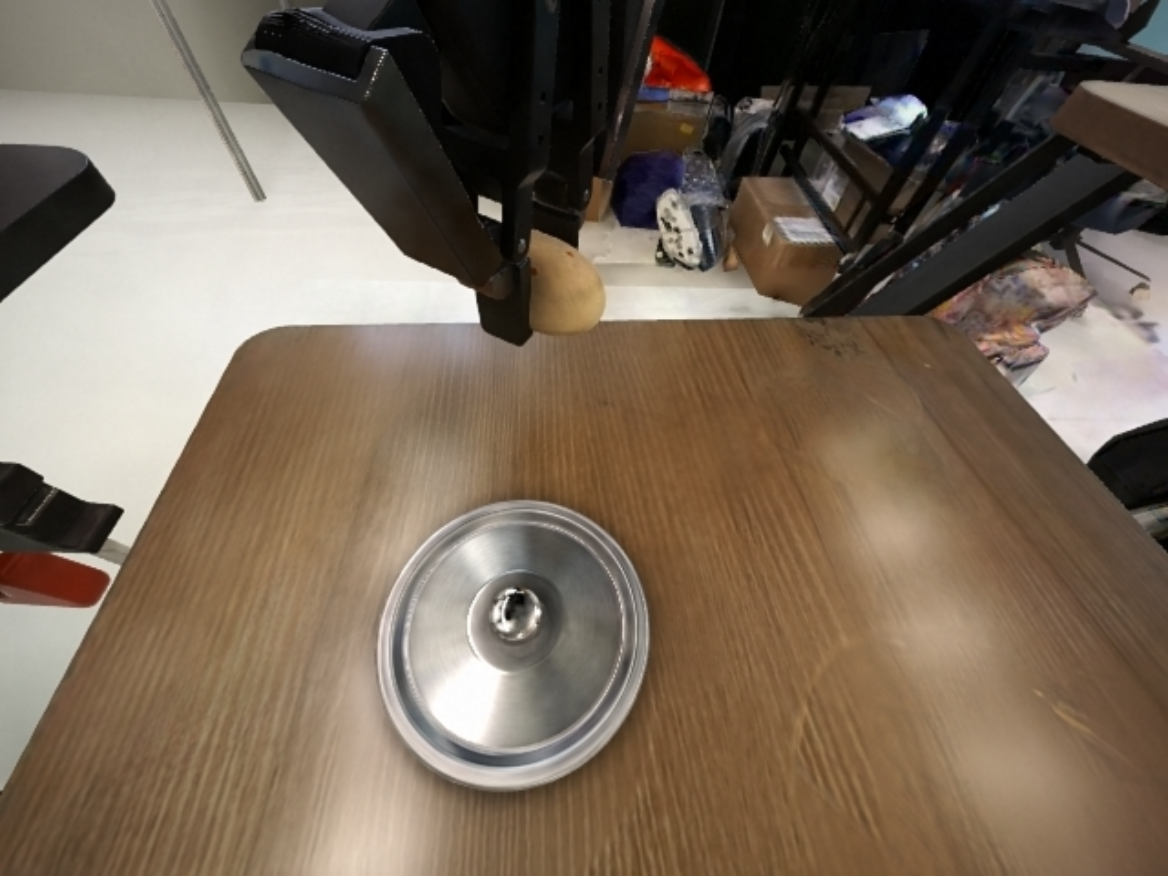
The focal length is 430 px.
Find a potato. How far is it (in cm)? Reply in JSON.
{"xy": [566, 300], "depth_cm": 15.7}
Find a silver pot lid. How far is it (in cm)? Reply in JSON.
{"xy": [541, 625], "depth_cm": 16.0}
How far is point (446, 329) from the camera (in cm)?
25.8
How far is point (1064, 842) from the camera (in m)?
0.14
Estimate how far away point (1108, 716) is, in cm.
15.8
